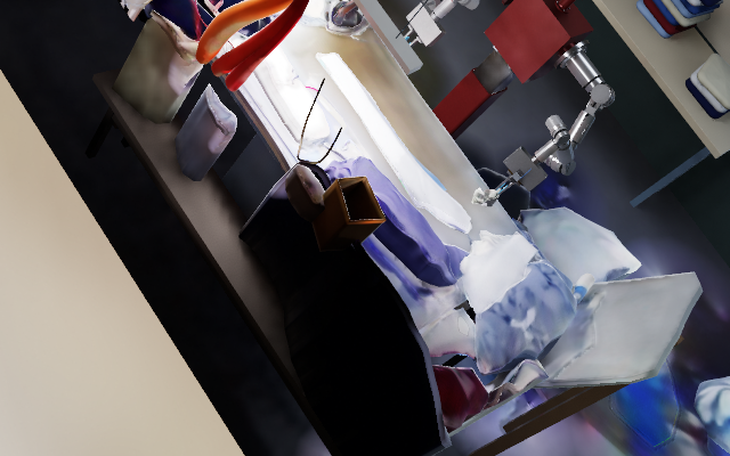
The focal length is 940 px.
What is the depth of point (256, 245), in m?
3.430
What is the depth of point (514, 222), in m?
3.735
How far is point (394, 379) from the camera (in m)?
2.904
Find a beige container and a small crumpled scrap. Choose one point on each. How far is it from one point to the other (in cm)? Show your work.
Beige container: pixel (156, 73), depth ≈ 333.8 cm
Small crumpled scrap: pixel (481, 196), depth ≈ 345.2 cm
Difference in the image plane ≈ 124.3 cm
Depth difference = 345.2 - 333.8 = 11.4 cm
Total distance = √(difference in the image plane² + depth difference²) = √(124.3² + 11.4²) = 124.8 cm
